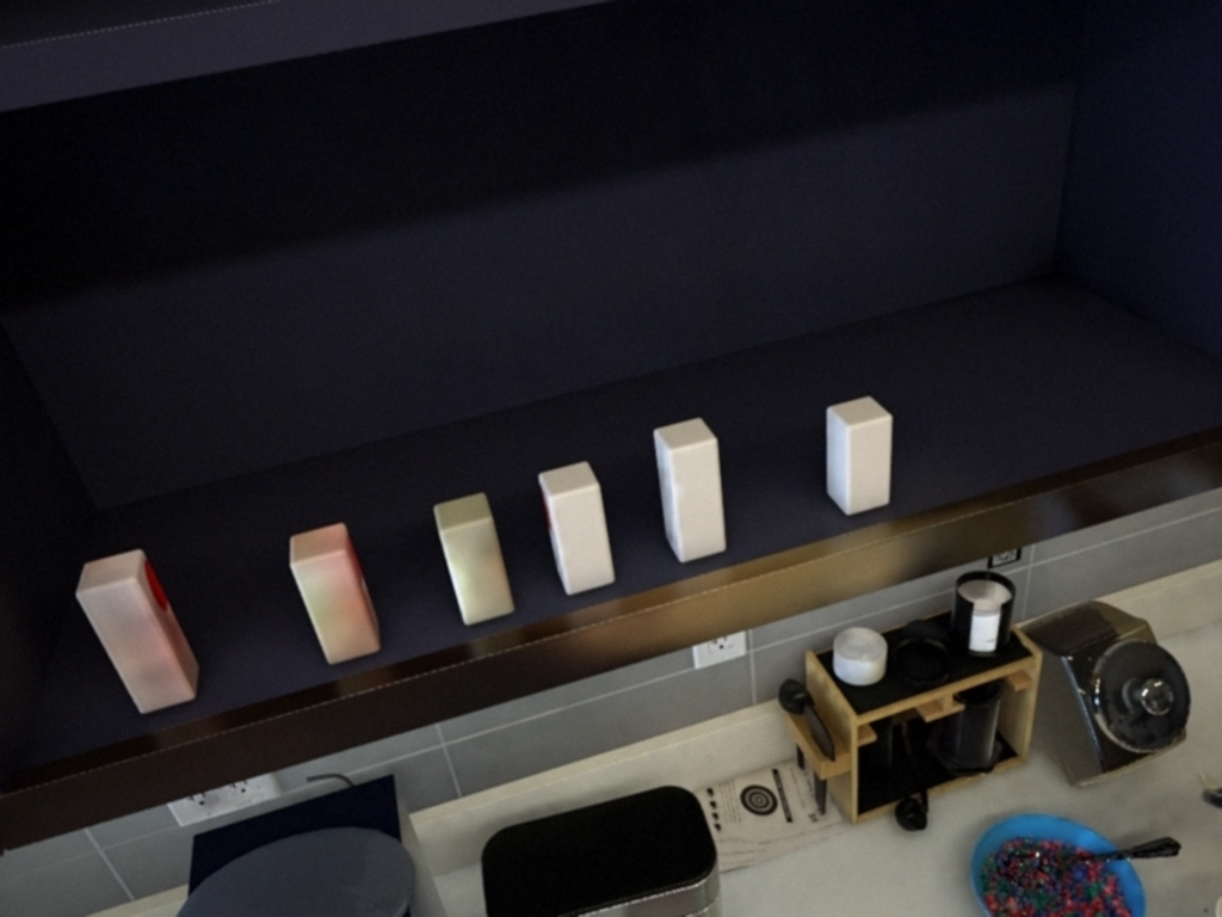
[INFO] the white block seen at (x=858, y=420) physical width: 1.8 inches.
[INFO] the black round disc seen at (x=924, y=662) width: 2.7 inches.
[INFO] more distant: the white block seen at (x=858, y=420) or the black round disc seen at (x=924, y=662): The black round disc.
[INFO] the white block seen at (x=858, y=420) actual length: 3.4 inches.
